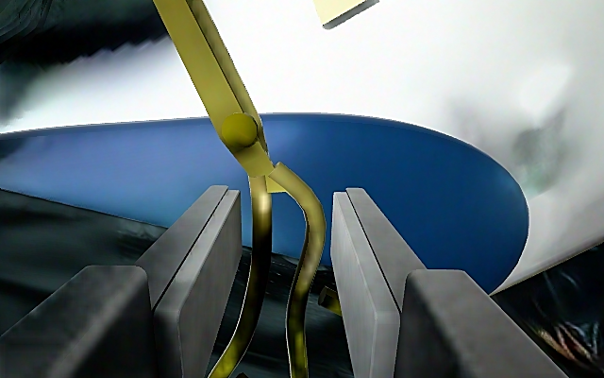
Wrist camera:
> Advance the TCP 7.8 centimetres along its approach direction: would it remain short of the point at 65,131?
Yes.
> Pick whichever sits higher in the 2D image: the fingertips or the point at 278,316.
The fingertips.
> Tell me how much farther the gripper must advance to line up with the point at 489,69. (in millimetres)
About 238 millimetres.
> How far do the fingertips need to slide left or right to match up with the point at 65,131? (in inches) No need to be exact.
Left by 5 inches.
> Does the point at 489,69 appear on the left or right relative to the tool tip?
Right.
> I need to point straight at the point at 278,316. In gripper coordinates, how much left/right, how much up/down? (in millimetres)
Left by 9 millimetres, down by 107 millimetres.
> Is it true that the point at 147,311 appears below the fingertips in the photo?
Yes.
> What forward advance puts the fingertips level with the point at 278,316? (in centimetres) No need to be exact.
About 10 centimetres.
